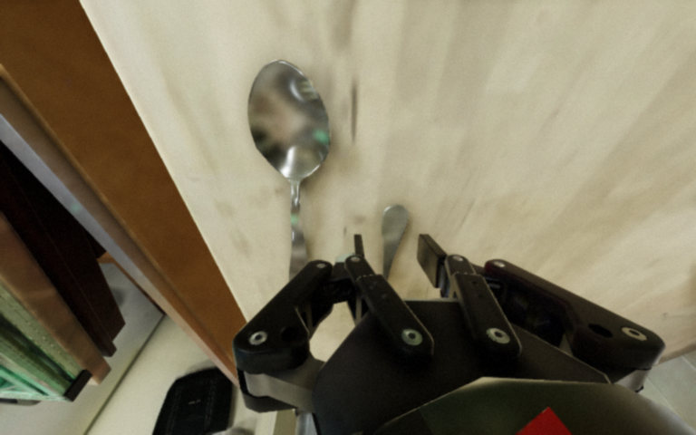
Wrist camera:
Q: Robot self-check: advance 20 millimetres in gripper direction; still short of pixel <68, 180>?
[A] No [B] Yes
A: B
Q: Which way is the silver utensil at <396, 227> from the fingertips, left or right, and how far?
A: 6 millimetres to the right
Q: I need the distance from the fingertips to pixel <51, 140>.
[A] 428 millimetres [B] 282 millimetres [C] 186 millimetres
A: B
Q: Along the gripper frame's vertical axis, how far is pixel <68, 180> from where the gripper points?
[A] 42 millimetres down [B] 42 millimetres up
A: B
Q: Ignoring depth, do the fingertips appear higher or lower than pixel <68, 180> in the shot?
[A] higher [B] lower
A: B
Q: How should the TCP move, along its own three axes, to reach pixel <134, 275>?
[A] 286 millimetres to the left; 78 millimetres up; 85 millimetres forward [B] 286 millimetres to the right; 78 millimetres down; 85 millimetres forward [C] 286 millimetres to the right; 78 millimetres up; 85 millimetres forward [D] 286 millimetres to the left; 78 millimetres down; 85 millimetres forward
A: D
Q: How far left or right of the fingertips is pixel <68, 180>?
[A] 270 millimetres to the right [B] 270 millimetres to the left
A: B
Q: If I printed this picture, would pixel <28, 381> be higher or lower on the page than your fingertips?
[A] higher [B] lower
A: B
